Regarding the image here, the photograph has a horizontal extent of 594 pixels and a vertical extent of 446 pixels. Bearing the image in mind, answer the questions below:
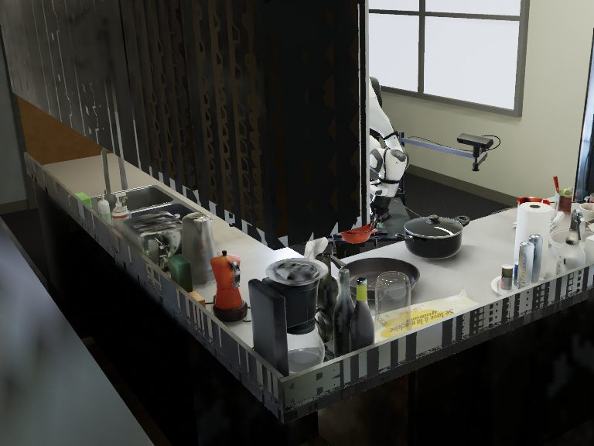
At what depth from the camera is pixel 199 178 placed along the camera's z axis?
2.156 meters

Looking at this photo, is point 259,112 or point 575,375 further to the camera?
point 575,375

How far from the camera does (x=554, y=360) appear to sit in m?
2.931

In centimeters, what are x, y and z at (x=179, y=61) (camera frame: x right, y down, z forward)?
(-35.0, -47.9, 209.3)

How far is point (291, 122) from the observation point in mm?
1751

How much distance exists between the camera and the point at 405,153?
2.904m

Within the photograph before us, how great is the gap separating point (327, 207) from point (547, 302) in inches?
43.01

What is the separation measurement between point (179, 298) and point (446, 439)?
3.773 feet

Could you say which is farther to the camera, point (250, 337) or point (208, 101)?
point (250, 337)

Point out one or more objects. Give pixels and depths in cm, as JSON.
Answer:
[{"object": "green coffee package", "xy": [183, 280], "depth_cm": 258.8}, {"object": "red moka pot", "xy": [223, 298], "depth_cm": 250.5}, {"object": "black pot", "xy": [442, 246], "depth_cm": 292.7}]

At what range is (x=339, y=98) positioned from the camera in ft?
5.928

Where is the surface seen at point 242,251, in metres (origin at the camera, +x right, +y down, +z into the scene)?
(-0.244, 0.126, 3.148)

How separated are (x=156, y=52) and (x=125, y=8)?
229 millimetres

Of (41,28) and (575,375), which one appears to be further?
(41,28)

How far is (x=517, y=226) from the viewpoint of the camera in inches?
108.23

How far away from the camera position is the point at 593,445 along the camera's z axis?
3.217 metres

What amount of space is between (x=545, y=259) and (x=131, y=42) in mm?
1739

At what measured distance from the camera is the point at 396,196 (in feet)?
12.569
